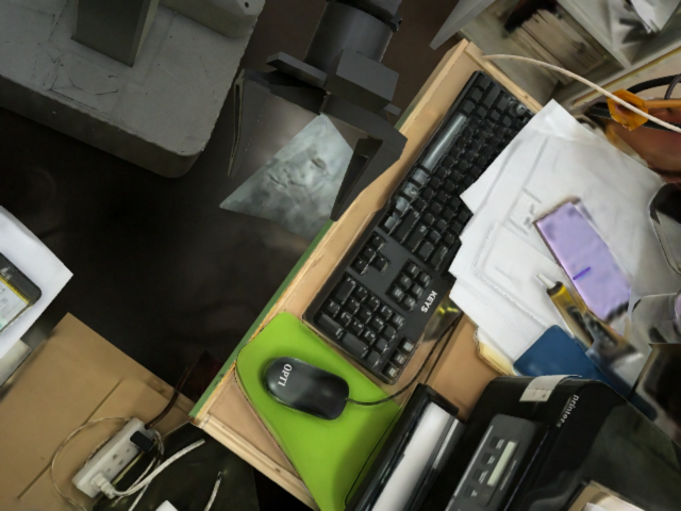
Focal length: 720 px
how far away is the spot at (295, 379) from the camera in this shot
roughly 87.0 centimetres

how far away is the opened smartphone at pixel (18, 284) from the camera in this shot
roughly 82.8 centimetres

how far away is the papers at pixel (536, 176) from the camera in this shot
roughly 98.8 centimetres

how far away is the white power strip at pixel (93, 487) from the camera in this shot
roughly 99.9 centimetres

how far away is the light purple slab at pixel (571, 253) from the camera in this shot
roughly 98.0 centimetres

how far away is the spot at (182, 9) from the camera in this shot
roughly 144.6 centimetres

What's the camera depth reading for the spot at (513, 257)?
roughly 95.1 centimetres

